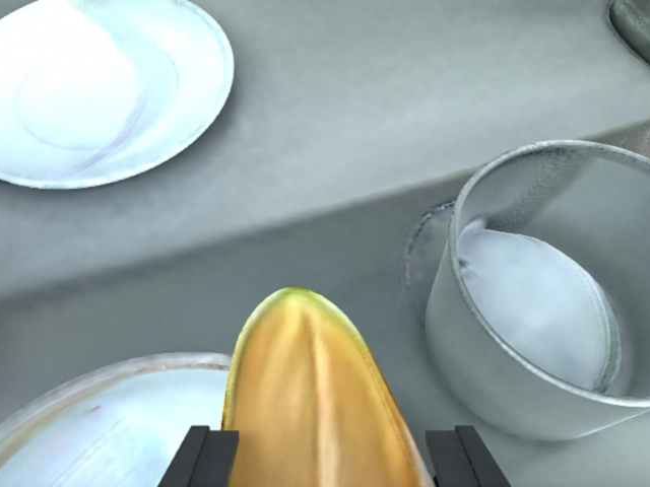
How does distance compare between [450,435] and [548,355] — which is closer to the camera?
[450,435]

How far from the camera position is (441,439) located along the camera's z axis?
135 millimetres

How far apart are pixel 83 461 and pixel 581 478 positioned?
0.755 ft

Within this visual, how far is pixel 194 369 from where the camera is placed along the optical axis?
0.22 m

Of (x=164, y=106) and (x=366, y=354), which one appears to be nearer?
(x=366, y=354)

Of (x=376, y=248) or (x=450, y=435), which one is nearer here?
(x=450, y=435)

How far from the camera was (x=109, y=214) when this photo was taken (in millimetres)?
343

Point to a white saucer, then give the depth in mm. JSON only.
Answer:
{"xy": [69, 82], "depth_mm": 397}

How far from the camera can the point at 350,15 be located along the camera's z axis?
1.455 ft

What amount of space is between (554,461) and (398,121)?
0.23 meters

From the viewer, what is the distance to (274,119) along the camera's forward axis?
0.39 m

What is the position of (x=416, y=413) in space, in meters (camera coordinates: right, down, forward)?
(0.047, 0.087, 0.282)

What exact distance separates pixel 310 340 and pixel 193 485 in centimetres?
5.3

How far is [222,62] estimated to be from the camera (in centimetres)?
39.0

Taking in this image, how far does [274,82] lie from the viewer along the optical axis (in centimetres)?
40.4

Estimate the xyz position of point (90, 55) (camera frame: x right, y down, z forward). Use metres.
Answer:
(-0.175, -0.141, 0.412)

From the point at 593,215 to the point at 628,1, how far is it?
238 mm

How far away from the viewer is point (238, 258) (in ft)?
1.08
